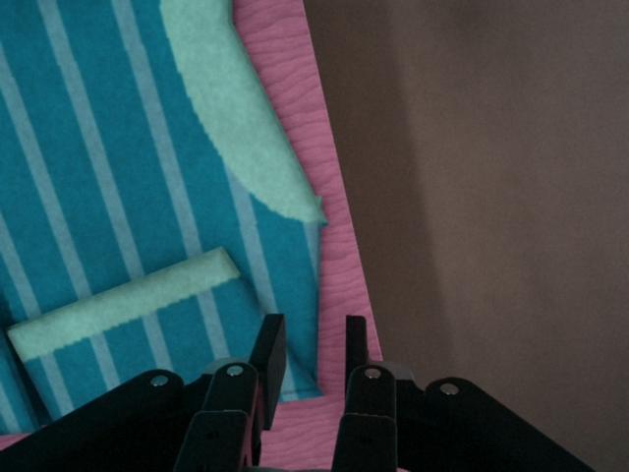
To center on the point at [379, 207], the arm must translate right.
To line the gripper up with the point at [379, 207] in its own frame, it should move 0.031 m right and 0.024 m up.
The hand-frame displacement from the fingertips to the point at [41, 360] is 0.125 m left, 0.027 m down and 0.025 m forward.
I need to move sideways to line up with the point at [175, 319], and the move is 0.062 m left.
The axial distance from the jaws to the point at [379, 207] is 0.132 m.
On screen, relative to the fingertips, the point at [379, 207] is higher.
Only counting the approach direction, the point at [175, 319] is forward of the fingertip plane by 0.026 m.
